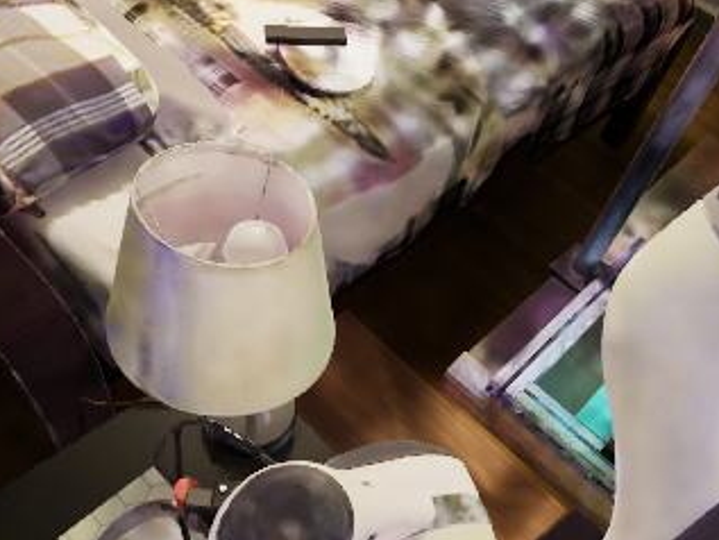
Measured from the camera, the farther of the table lamp located at (237,348) and the remote control located at (291,35) is the remote control.
The range from the camera to the spot at pixel (447,73) is 149 centimetres.
Comparing the white disc located at (354,69) with the spot at pixel (420,262), the object at greater depth is the spot at pixel (420,262).
